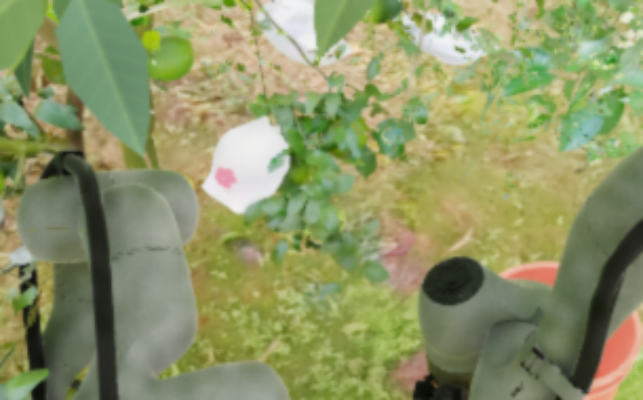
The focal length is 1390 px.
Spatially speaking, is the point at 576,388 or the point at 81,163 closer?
the point at 576,388

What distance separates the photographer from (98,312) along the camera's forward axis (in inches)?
56.29

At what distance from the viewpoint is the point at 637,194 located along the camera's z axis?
1.26 meters

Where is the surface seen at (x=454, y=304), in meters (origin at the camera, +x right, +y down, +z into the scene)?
(0.144, 0.113, 1.508)

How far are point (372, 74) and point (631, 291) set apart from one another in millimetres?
776

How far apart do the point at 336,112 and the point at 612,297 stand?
0.74m

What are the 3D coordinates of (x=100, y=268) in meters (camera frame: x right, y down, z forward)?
(-0.232, 0.072, 1.462)

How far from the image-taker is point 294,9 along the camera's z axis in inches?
82.71

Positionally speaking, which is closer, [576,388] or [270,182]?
[576,388]

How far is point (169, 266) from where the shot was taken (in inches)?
61.75

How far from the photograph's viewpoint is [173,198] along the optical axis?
5.620 ft

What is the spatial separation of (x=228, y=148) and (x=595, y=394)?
2.448ft

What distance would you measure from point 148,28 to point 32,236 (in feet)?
2.19

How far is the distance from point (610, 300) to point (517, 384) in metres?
0.20

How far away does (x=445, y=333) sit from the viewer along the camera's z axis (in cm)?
153.8

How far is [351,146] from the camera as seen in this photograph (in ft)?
6.49

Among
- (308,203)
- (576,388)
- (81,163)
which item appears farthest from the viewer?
(308,203)

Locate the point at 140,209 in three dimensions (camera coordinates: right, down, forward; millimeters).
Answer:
(-207, 11, 1593)

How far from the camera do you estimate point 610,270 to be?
48.81 inches

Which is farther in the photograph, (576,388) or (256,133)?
(256,133)

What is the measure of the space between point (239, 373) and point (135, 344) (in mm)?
118

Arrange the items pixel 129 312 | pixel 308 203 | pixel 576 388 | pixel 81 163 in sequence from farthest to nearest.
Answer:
1. pixel 308 203
2. pixel 81 163
3. pixel 129 312
4. pixel 576 388

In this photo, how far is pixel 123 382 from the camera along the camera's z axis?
1497 millimetres
